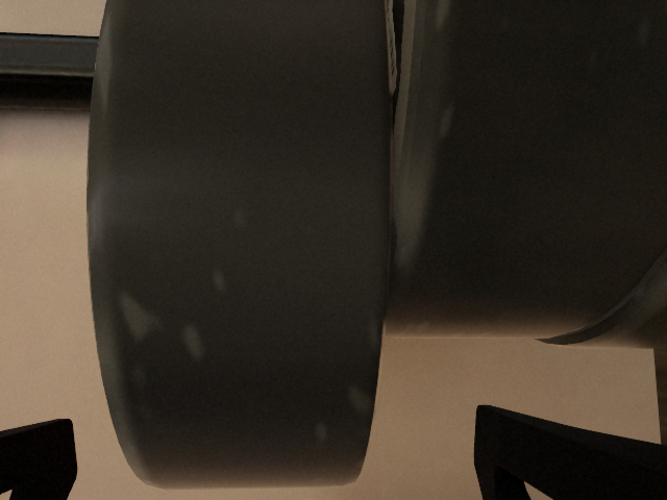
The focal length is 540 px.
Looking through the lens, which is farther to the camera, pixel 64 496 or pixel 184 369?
pixel 64 496

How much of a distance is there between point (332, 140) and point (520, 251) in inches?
1.48

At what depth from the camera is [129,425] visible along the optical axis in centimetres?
9.8

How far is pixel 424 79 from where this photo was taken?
0.076 metres

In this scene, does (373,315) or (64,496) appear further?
(64,496)

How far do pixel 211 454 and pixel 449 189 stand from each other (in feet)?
0.225

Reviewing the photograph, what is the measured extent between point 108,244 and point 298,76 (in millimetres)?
41

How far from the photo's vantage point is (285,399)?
0.317ft

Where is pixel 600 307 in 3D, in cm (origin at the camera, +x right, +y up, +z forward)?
(5.4, -1.2, 10.8)

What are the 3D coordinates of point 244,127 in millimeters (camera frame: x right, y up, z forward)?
(-14, 20, 86)

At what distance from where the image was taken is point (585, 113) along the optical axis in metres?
0.079

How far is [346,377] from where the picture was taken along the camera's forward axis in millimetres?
95

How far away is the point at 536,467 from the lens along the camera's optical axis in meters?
0.086

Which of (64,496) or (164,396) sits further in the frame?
(64,496)

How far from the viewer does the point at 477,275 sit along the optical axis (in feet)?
0.319

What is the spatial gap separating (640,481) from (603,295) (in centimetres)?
5.1

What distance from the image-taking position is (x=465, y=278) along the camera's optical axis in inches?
3.85

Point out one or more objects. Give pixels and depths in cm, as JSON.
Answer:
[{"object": "grey duct tape roll", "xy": [199, 196], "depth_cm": 8.5}]
